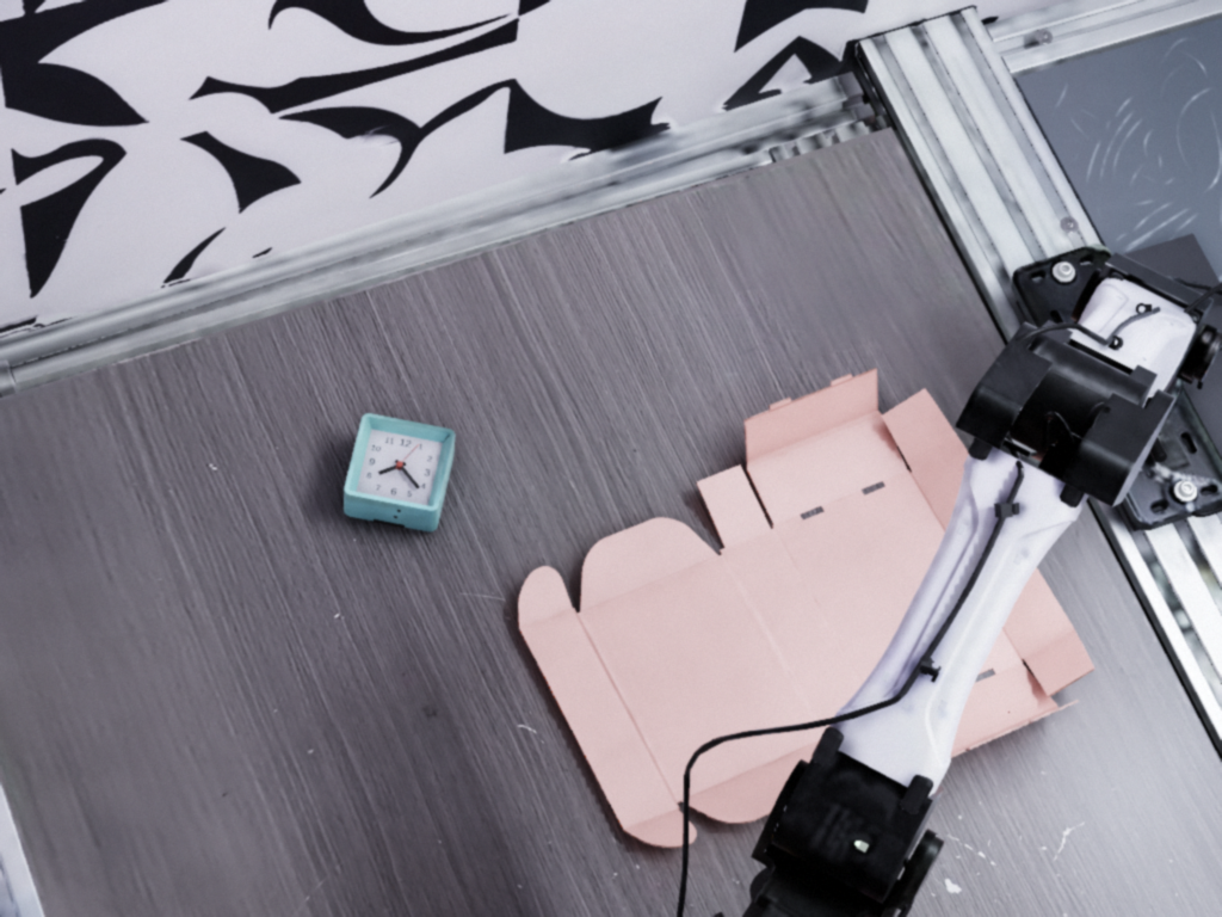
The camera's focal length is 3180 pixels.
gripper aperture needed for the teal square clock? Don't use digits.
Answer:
six centimetres
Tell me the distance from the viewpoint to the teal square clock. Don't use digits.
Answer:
two hundred centimetres
